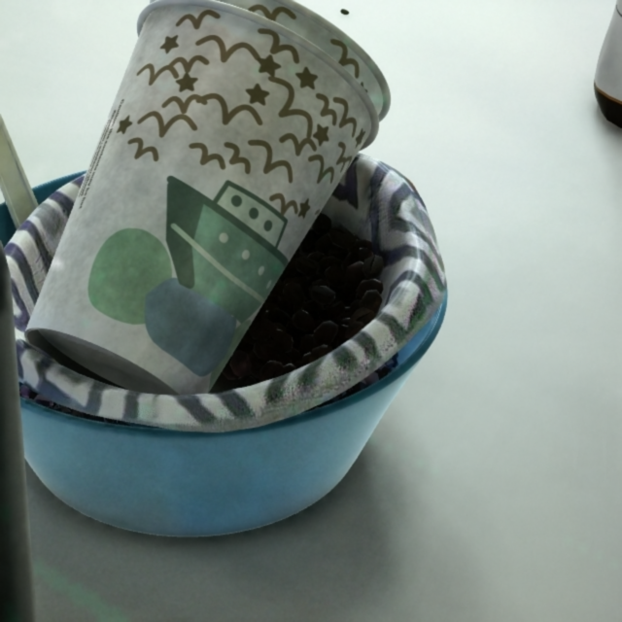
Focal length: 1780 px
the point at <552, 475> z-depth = 0.637 m.
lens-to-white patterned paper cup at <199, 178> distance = 0.545 m.
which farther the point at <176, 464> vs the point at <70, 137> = The point at <70, 137>.
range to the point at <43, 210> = 0.614 m.
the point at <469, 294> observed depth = 0.735 m.
